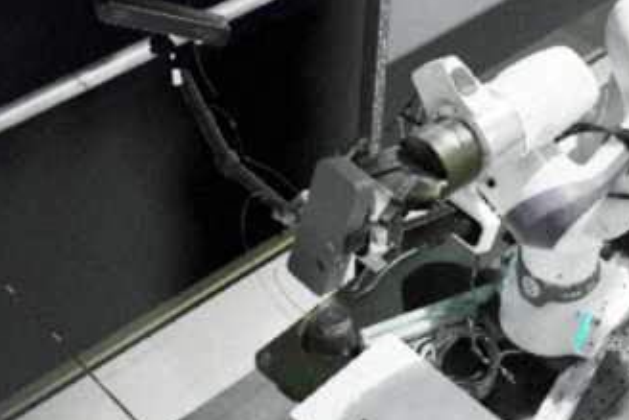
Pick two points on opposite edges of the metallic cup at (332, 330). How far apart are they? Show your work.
Real span ≈ 8.3 cm
Edges: (332, 303), (332, 358)
Span in pixels = 358 - 303 = 55 px
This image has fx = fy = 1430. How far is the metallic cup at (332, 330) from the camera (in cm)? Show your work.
Depth = focal length · real span / span in pixels = 1430 · 8.3 / 55 = 215.8 cm
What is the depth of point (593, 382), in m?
2.139
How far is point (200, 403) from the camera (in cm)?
294.8
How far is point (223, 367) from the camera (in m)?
3.022
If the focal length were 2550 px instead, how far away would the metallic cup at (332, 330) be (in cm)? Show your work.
Depth = focal length · real span / span in pixels = 2550 · 8.3 / 55 = 384.8 cm
